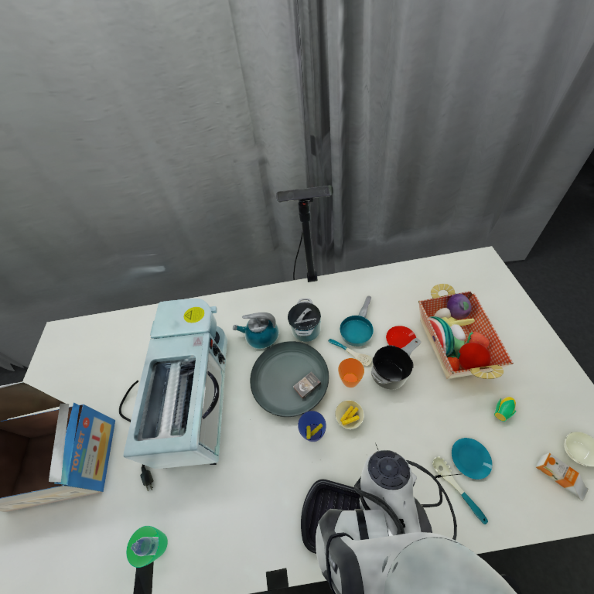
**depth from camera for the small brown food box at column 311, row 385**
Approximately 39 inches.

**the depth at the black pot at column 390, row 376?**
Approximately 39 inches.

**So how far away from us is the toy box at column 67, row 471 in this picture?**
Approximately 31 inches.

